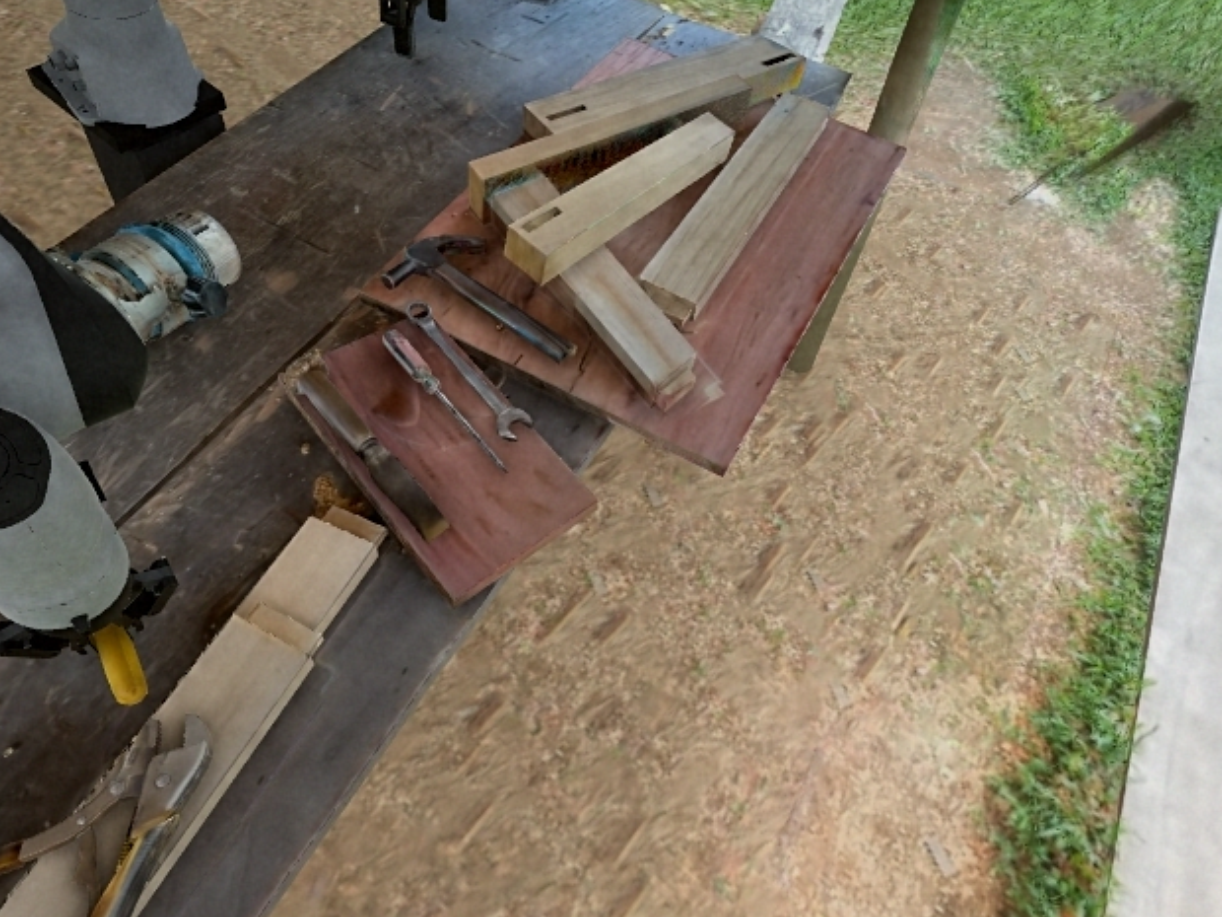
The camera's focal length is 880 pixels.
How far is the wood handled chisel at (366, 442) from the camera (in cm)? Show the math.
Actual size ≈ 25.3 cm
Opposite edges: (293, 361), (445, 530)
Size in pixels = √((445 - 293)² + (530 - 361)²) = 227 px
Depth = focal length · actual size / size in pixels = 880 · 25.3 / 227 = 98.1 cm
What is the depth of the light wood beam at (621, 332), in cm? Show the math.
Actual size ≈ 8.9 cm
Opposite edges: (601, 350), (655, 304)
Size in pixels = √((655 - 601)² + (350 - 304)²) = 71 px
Depth = focal length · actual size / size in pixels = 880 · 8.9 / 71 = 110.3 cm
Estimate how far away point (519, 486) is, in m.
0.95
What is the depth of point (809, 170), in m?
1.37
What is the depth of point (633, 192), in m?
1.15
